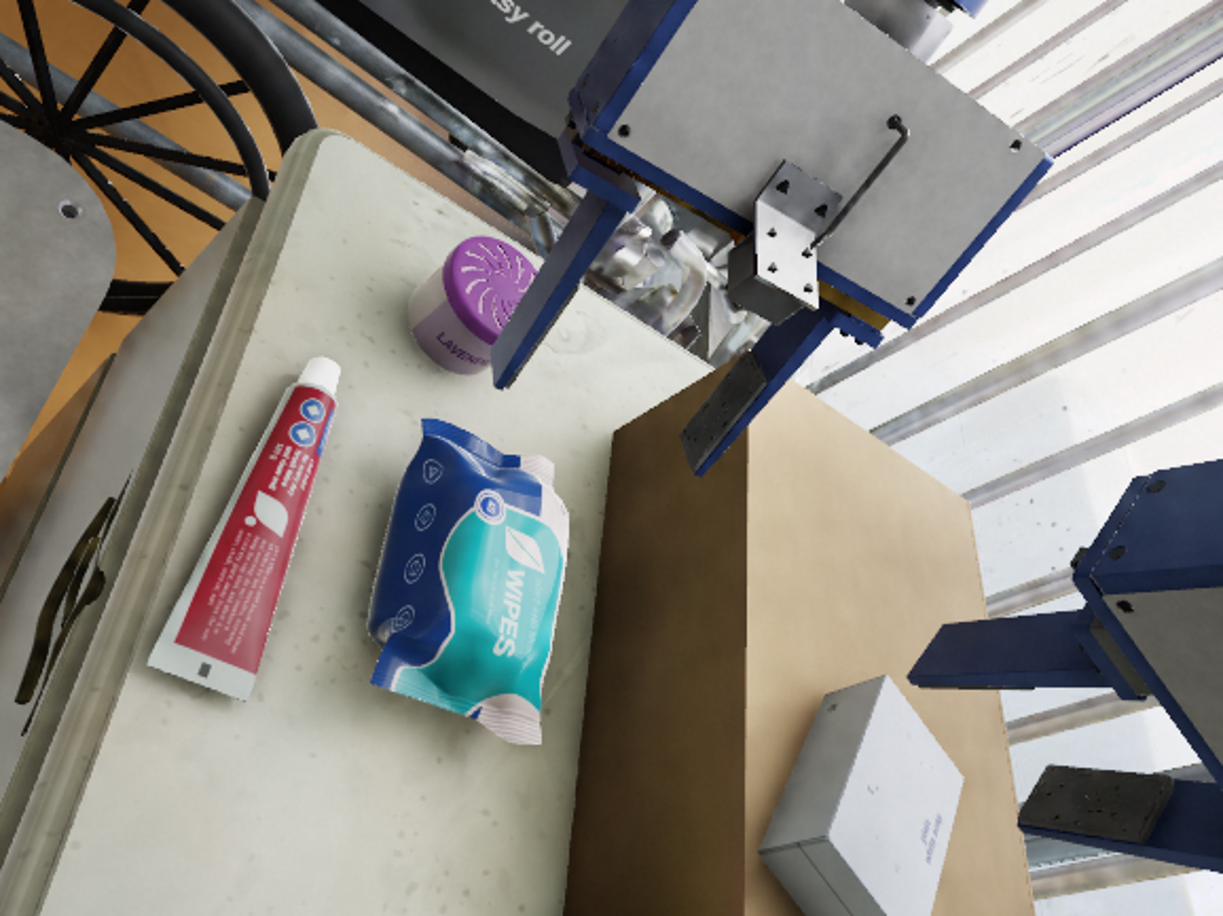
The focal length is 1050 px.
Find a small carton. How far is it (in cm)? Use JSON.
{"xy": [887, 823], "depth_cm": 39.5}
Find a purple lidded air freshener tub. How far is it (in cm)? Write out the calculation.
Position in the image: (434, 307)
Edges: (419, 285), (472, 374)
Span in pixels = √((472 − 419)² + (374 − 285)²) = 104 px
True span ≈ 5.2 cm
Distance from the camera = focal length × true span ÷ span in pixels = 1050 × 5.2 ÷ 104 = 52.5 cm
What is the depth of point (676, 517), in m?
0.519
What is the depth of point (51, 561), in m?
0.492
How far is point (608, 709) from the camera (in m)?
0.484
